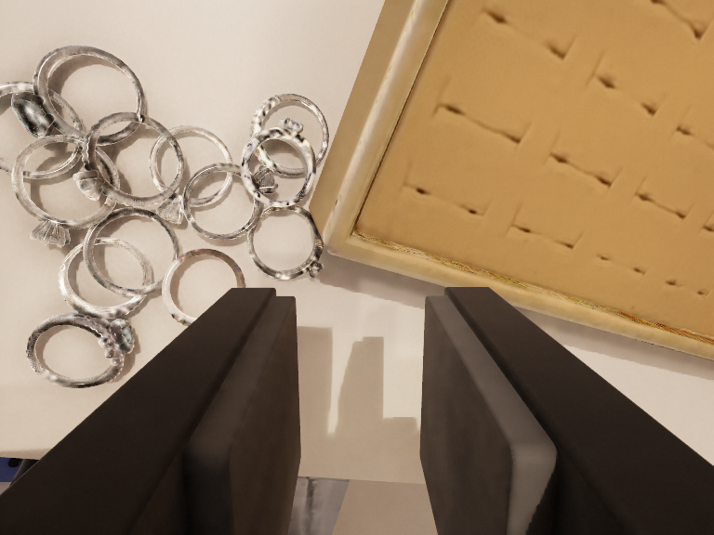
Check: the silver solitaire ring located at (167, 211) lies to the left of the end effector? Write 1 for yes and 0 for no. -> 1
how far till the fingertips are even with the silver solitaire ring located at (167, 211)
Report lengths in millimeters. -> 46 millimeters forward.
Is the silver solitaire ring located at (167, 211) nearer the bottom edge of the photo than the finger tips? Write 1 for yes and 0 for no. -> 0.
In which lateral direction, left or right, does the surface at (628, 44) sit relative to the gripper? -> Hmm, right.
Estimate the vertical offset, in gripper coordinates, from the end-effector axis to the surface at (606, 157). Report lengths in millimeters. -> Move the gripper 33 millimeters up.
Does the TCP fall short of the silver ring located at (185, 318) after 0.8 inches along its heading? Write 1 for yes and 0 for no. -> 1
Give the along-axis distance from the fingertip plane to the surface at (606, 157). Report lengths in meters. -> Roughly 0.059 meters ahead of the tips.
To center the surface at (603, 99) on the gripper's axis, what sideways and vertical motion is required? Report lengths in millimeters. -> You'd move 61 millimeters right and 47 millimeters up.
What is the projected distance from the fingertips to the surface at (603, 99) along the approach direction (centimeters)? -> Still 5.4 centimeters.
